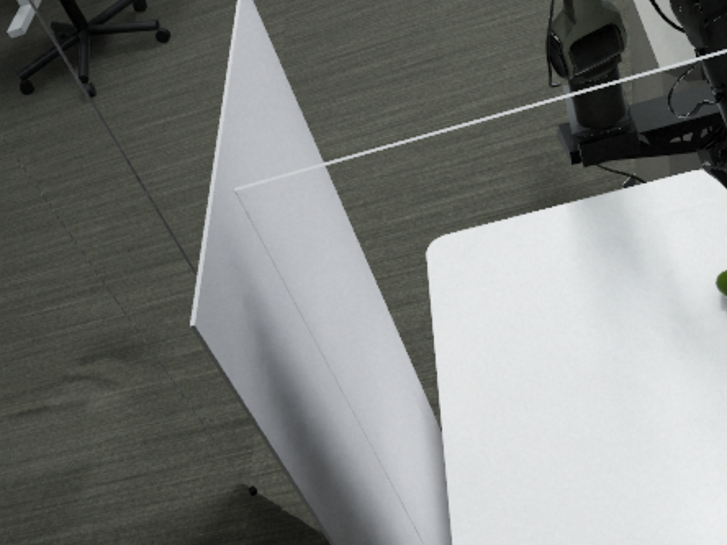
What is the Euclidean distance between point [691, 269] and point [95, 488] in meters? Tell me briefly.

Close to 1.62 m.

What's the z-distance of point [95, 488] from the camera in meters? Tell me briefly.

2.41 m or so.

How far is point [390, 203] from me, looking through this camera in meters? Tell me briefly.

About 2.83 m.

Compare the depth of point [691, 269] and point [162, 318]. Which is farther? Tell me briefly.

Looks like point [162, 318].

